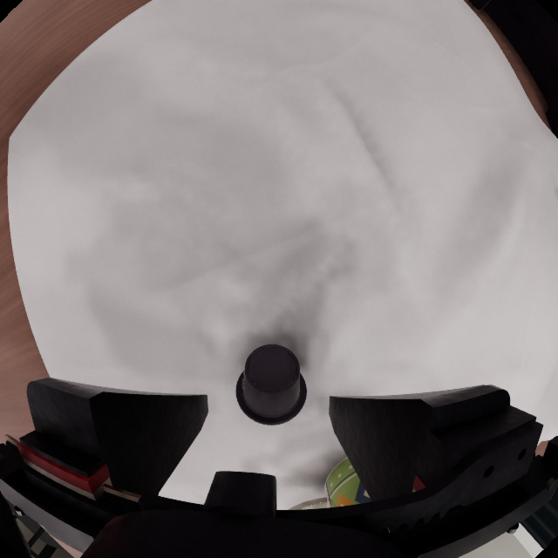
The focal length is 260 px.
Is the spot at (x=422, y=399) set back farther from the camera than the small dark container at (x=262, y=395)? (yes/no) No.
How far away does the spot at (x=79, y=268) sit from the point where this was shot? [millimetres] 138 millimetres.
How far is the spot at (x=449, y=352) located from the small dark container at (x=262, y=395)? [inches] I get 5 inches.
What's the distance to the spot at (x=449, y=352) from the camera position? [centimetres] Depth: 15 centimetres.
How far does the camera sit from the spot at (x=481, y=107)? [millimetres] The camera is 133 millimetres from the spot at (x=481, y=107).
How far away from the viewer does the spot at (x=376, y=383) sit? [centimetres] It's about 15 centimetres away.
